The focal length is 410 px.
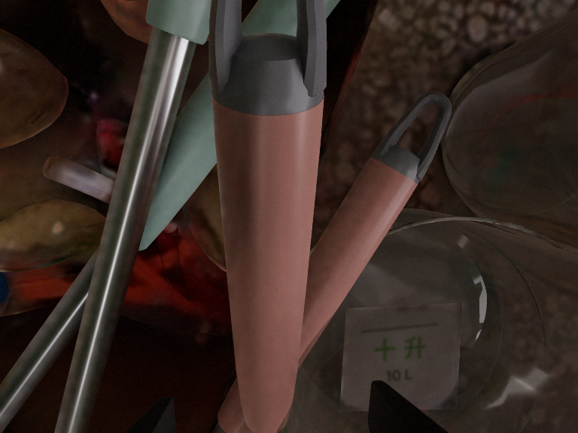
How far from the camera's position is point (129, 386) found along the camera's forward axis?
297 mm

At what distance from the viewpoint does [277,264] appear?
4.41 inches

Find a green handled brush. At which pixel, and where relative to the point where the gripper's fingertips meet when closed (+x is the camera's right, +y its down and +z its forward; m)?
(146, 156), offset (-0.050, -0.073, 0.048)

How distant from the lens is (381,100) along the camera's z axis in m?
0.40

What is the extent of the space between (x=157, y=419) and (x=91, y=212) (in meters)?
0.21

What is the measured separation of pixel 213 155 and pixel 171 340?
0.24 m

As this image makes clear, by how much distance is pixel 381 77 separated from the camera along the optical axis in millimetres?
398

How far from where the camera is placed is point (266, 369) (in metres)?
0.15

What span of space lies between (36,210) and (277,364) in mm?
195

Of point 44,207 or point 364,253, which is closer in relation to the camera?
point 364,253

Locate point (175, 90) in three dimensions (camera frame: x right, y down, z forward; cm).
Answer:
(-4.1, -4.6, 14.9)

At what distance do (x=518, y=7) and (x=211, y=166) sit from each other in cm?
36.9

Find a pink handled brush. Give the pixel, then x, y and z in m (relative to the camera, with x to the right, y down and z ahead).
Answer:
(267, 298), at (-0.006, 0.024, 0.120)

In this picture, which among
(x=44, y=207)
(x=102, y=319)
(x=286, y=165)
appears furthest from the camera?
(x=44, y=207)

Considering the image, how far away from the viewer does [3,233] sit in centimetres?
25.2

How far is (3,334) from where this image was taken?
0.30 meters

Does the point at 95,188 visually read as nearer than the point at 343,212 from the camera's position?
No

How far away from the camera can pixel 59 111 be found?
0.22 m

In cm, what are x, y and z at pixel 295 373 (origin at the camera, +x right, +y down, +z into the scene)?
(0.3, 6.2, 16.2)
